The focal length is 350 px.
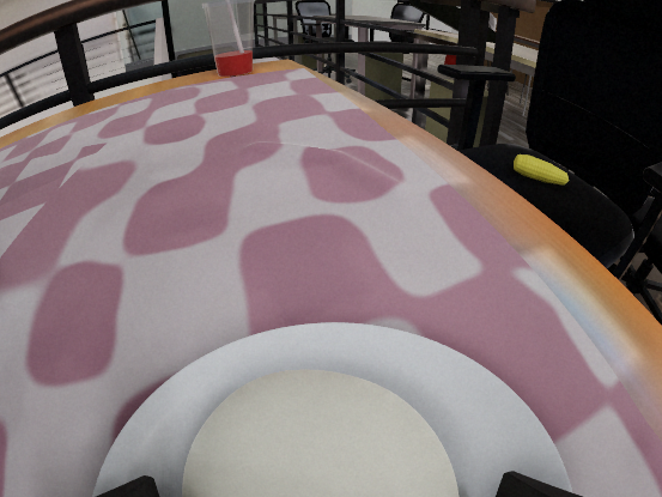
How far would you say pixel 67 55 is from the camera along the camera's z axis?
0.577m

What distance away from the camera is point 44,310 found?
15.3 centimetres

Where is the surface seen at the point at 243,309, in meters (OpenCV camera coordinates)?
(-0.041, 0.029, 0.161)

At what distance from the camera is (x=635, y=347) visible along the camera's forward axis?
0.455 ft

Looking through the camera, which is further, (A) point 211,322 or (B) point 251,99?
(B) point 251,99

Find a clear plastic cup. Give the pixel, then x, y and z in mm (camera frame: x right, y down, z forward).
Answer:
(231, 42), at (-172, -368, 532)

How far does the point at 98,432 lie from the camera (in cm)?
10.5

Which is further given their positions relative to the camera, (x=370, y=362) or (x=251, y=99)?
(x=251, y=99)

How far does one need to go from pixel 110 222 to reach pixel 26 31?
2.498 ft

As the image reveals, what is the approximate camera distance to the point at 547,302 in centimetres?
16.2

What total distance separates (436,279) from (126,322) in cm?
15.9

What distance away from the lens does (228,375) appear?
119 millimetres

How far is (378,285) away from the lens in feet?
0.568

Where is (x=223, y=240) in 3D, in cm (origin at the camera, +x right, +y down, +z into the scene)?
(-6.4, -0.5, 20.1)

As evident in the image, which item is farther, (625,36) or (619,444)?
(625,36)

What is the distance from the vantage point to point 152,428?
0.099 meters

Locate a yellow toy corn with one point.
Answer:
(538, 169)

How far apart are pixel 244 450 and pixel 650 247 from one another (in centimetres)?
131.9

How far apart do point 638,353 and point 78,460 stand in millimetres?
275
